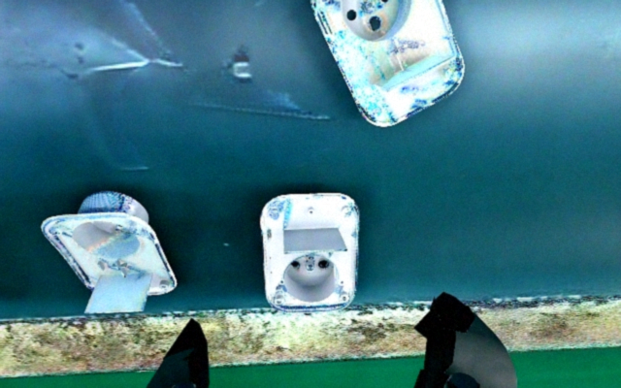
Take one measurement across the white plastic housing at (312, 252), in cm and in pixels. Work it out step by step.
Actual size ≈ 5.7 cm
Endpoints: (263, 255), (358, 251)
Apparent size = √((358 − 263)² + (255 − 251)²) = 95 px
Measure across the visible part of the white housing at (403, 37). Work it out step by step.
Actual size ≈ 5.6 cm
Endpoints: (339, 68), (448, 17)
Apparent size = √((448 − 339)² + (68 − 17)²) = 120 px
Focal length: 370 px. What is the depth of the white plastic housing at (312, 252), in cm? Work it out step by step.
Distance from the camera = focal length × actual size / apparent size = 370 × 5.7 / 95 = 22.2 cm
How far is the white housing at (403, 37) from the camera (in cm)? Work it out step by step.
Distance from the camera = focal length × actual size / apparent size = 370 × 5.6 / 120 = 17.3 cm
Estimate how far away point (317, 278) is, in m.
0.248
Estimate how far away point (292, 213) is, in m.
0.211
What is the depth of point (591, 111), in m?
0.221
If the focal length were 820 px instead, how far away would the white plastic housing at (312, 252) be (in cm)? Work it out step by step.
Distance from the camera = focal length × actual size / apparent size = 820 × 5.7 / 95 = 49.2 cm
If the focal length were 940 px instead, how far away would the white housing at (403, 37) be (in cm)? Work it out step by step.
Distance from the camera = focal length × actual size / apparent size = 940 × 5.6 / 120 = 43.9 cm
